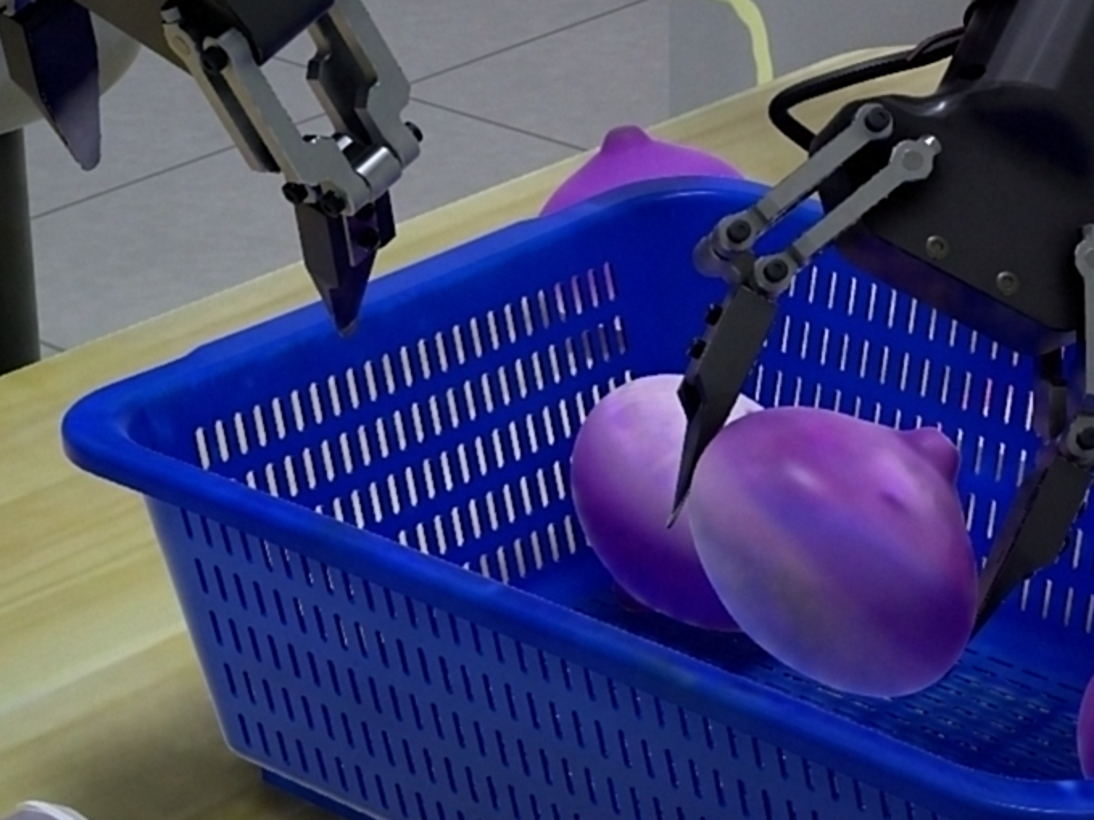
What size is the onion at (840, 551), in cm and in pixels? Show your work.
Physical size: about 7.0 cm
Opposite edges: (691, 527), (977, 574)
Size in the image = sqrt((977 - 691)^2 + (574 - 527)^2) = 290 px
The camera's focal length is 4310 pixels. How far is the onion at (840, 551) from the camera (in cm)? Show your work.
Distance = focal length * physical size / size in the image = 4310 * 7.0 / 290 = 104.0 cm
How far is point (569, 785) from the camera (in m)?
1.045
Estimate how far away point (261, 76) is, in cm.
95.5
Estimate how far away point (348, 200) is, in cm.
96.9
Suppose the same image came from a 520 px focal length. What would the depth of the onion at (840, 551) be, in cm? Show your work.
Distance = focal length * physical size / size in the image = 520 * 7.0 / 290 = 12.6 cm
